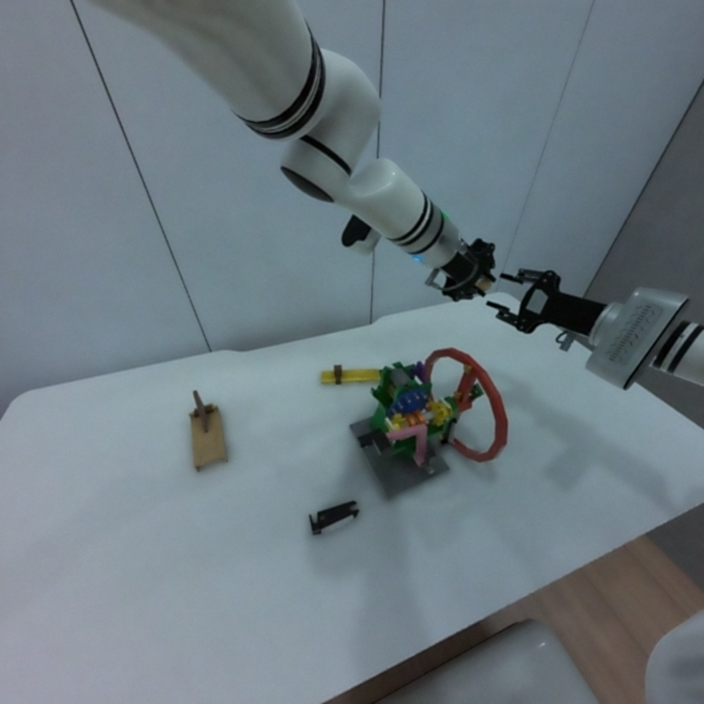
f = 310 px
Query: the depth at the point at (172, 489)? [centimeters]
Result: Approximately 47.6 cm.
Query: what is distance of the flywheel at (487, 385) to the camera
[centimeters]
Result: Approximately 39.7 cm.
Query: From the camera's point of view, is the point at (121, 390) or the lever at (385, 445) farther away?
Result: The point at (121, 390).
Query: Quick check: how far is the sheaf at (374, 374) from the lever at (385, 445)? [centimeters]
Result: Approximately 27.6 cm.
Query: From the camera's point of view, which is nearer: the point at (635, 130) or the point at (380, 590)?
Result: The point at (380, 590).
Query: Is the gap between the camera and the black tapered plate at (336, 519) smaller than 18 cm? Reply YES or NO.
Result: NO.
